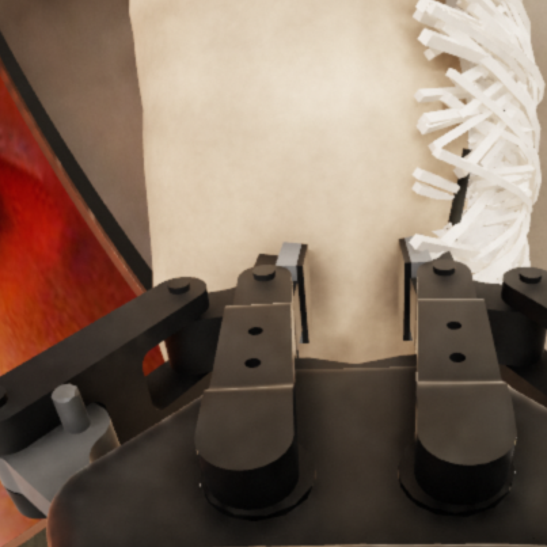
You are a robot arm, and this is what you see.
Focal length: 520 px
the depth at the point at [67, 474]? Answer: about 0.075 metres
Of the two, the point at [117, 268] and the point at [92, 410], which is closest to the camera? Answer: the point at [92, 410]
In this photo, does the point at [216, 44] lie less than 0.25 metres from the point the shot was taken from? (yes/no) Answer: yes
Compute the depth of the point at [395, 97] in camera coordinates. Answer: about 0.115 metres
